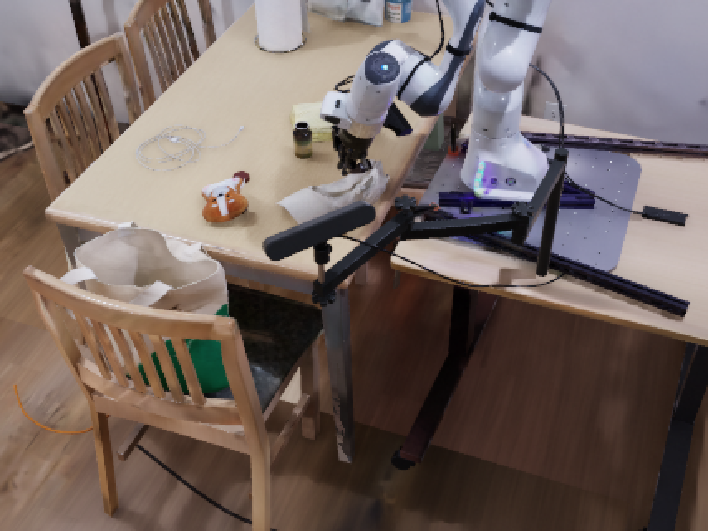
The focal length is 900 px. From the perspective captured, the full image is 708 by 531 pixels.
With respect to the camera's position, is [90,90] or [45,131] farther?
[90,90]

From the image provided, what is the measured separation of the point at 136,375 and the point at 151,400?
3.39 inches

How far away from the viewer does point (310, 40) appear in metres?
2.758

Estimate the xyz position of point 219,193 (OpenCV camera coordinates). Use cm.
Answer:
(-30.8, -16.6, 206.7)

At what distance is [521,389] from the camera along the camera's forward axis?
8.824 ft

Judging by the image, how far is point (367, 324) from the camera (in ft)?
9.538

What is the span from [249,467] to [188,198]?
0.801 meters

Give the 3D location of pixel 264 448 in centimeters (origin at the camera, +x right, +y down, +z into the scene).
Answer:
(-20.5, 42.0, 205.9)

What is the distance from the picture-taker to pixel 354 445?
2.474 metres

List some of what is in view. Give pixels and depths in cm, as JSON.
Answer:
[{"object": "wooden chair", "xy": [57, 83], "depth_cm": 240.0}, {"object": "dark open pill bottle", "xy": [304, 146], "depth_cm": 224.7}]

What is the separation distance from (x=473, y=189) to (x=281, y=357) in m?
0.615

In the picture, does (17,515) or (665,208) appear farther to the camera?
(17,515)

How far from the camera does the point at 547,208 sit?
1804 millimetres

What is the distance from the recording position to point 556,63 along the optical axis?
2893 millimetres

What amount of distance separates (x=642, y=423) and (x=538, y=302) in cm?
92.0

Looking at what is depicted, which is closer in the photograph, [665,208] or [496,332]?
[665,208]

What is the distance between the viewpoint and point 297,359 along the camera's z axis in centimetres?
221.1

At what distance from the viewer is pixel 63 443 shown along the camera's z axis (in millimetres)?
2562
